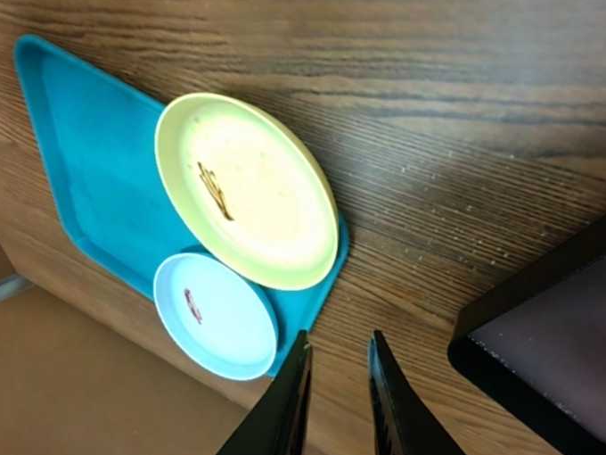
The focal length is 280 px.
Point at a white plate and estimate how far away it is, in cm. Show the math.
Pixel: (222, 314)
Edge pixels: (155, 275), (275, 354)
Span in the image = sqrt((275 - 155)**2 + (354 - 275)**2) = 144 px
Actual span ~ 18.5 cm
Depth = focal length * actual span / span in the image = 280 * 18.5 / 144 = 36.0 cm
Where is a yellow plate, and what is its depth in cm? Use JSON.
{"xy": [293, 237], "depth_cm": 25.8}
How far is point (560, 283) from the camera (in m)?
0.190
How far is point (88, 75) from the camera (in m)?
0.282
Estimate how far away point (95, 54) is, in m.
0.271
